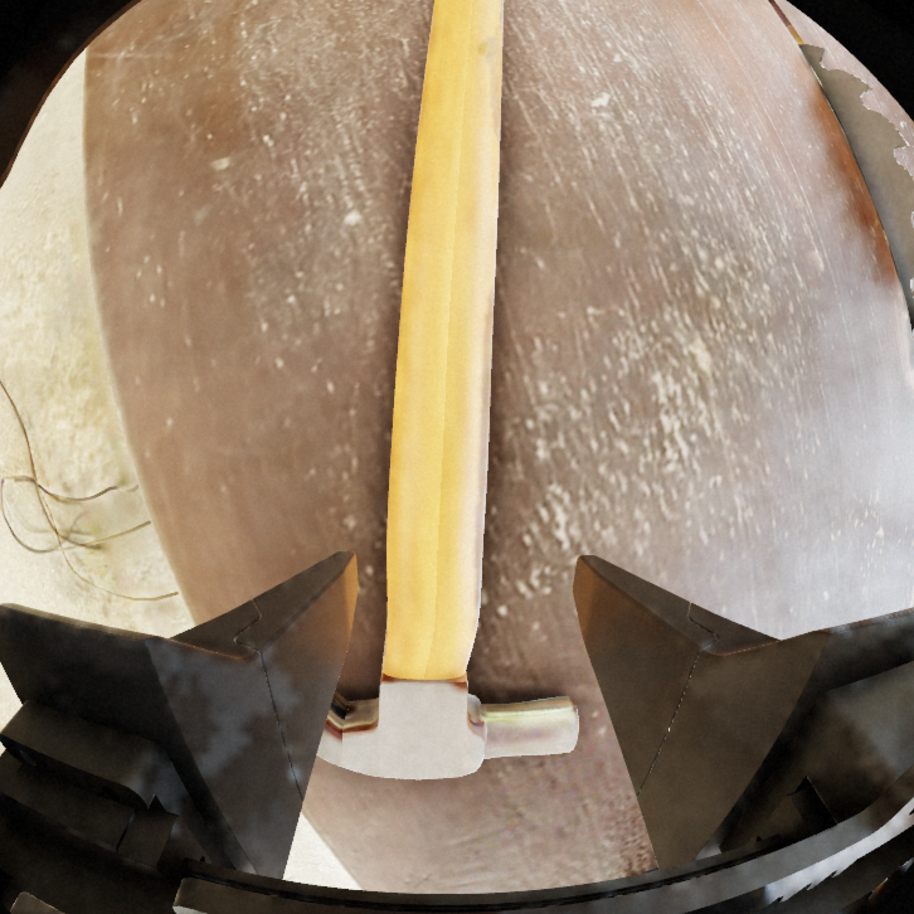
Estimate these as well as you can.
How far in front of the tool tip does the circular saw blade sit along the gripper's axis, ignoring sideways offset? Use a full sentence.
Along the tool axis, the circular saw blade sits beyond the tool tip by 97 millimetres.
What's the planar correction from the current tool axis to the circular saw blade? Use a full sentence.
The sideways and vertical offset from the gripper's axis to the circular saw blade is 231 millimetres to the right and 194 millimetres up.
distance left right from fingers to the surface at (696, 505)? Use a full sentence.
Centering the tool tip on the surface at (696, 505) calls for a sideways translation of 97 millimetres to the right.
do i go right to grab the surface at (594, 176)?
Yep
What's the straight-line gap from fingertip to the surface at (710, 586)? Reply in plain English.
Straight-line range from the fingertips to the surface at (710, 586): 131 millimetres.
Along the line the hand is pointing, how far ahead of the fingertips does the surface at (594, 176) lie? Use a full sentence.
The approach depth from the fingertips to the surface at (594, 176) is about 88 millimetres.
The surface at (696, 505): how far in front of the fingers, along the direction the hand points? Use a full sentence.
In the gripper's forward direction, the gap from the tips to the surface at (696, 505) measures 64 millimetres.
